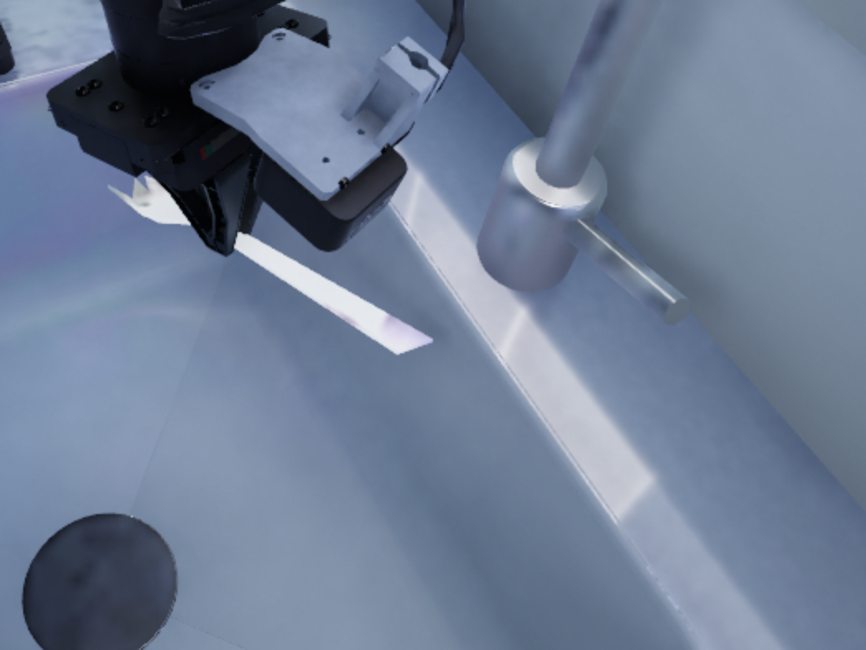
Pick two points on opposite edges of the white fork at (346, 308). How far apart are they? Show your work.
Physical size ~ 9.8 cm
Edges: (235, 245), (417, 348)
Size in the image = sqrt((417 - 235)**2 + (348 - 245)**2) = 209 px
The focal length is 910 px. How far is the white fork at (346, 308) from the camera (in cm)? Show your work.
Distance from the camera = focal length * physical size / size in the image = 910 * 9.8 / 209 = 42.7 cm
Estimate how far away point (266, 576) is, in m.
0.490
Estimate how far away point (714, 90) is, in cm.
36.0
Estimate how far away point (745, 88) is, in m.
0.346
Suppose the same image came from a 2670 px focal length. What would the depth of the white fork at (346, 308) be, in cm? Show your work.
Distance from the camera = focal length * physical size / size in the image = 2670 * 9.8 / 209 = 125.2 cm
